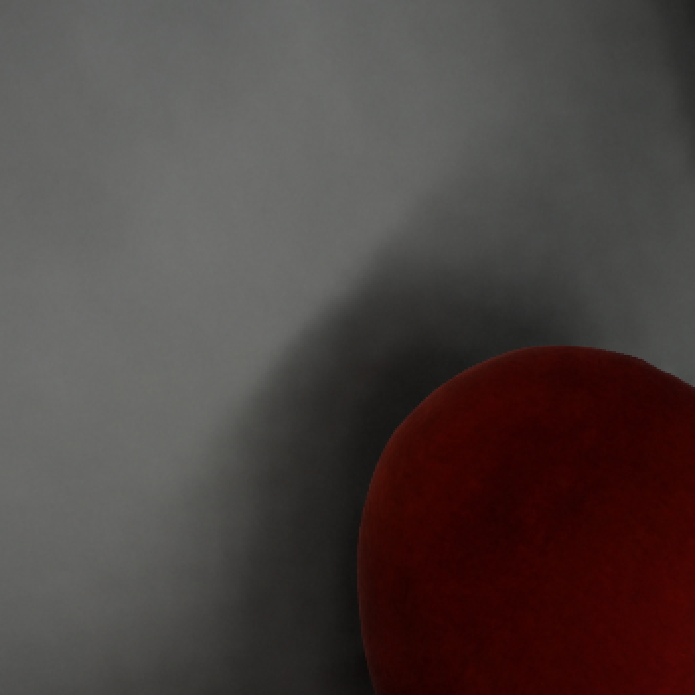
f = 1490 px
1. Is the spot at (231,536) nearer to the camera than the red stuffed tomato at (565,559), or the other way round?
red stuffed tomato at (565,559)
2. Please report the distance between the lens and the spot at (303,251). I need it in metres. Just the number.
0.261
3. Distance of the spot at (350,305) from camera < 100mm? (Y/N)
N
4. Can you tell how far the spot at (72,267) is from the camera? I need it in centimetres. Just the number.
23.6
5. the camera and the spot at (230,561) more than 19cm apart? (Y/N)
Y
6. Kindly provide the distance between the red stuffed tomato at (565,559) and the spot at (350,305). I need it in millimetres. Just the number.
66
